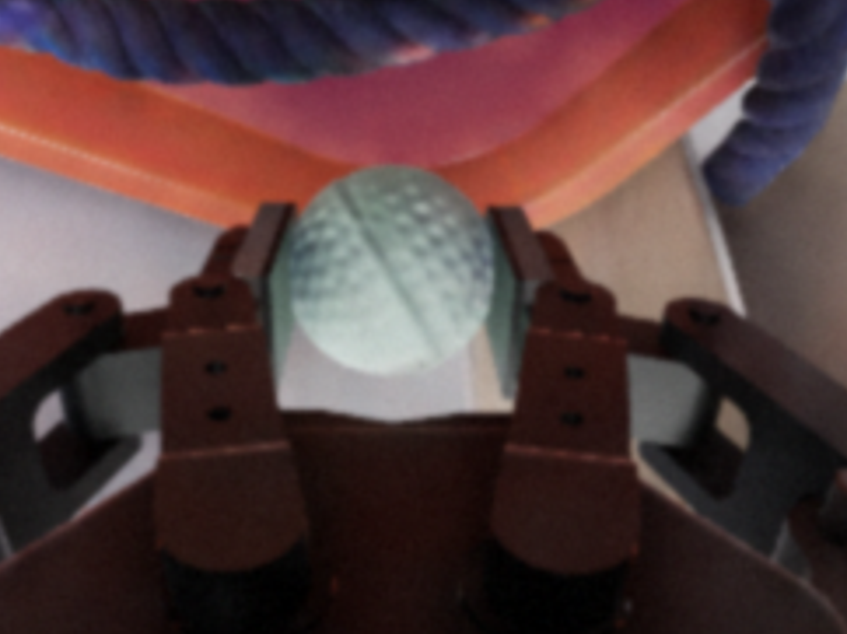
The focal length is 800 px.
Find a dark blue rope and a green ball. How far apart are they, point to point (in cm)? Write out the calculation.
Dark blue rope: at (176, 36), depth ≈ 13.6 cm
Green ball: at (365, 302), depth ≈ 13.3 cm
Difference in the image plane ≈ 5.9 cm
Depth difference = 13.6 - 13.3 = 0.3 cm
Total distance = √(difference in the image plane² + depth difference²) = √(5.9² + 0.3²) = 5.9 cm
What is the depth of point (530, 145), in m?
0.181
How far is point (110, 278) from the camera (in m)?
0.165
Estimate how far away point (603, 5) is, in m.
0.149
